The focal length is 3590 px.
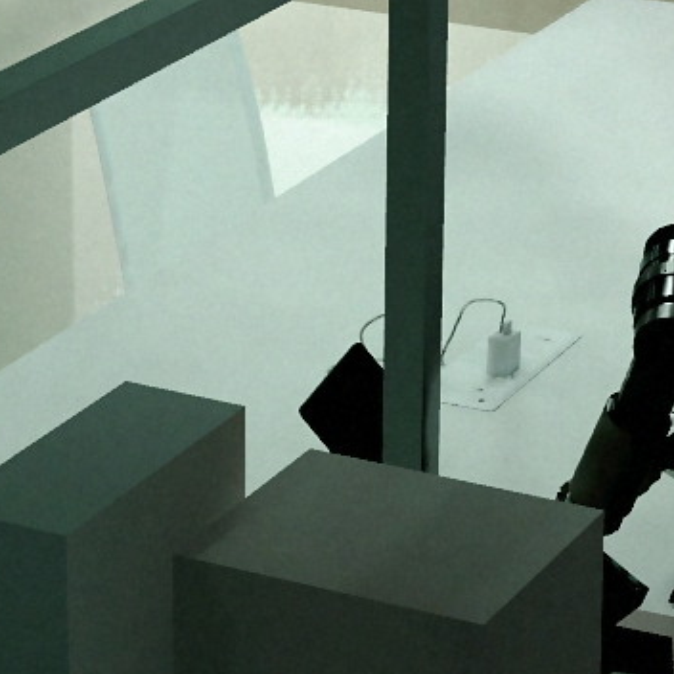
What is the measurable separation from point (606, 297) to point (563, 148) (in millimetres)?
652

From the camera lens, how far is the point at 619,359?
459.2 cm

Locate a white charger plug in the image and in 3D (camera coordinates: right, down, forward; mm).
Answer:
(500,347), at (205, 13, 4510)

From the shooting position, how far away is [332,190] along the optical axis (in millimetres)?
5218

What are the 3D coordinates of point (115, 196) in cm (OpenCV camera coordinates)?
(-32.7, -20.8, 531.3)

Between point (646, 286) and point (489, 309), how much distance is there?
137.1 cm

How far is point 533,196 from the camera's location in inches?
204.76

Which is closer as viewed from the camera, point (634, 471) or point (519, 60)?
point (634, 471)

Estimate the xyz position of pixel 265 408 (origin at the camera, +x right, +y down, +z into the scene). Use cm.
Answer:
(-8.8, 8.8, 442.3)

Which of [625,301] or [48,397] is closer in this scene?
[48,397]

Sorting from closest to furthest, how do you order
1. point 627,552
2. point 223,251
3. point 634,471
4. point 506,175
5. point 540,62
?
point 634,471 < point 627,552 < point 223,251 < point 506,175 < point 540,62

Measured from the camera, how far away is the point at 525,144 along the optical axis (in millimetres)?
5430

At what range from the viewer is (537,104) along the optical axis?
18.449ft

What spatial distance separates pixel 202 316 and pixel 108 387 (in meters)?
0.28

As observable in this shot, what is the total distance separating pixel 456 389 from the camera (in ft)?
14.71

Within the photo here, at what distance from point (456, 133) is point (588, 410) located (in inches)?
44.71

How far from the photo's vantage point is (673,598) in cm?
390.2

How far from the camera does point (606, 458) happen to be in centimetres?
343.4
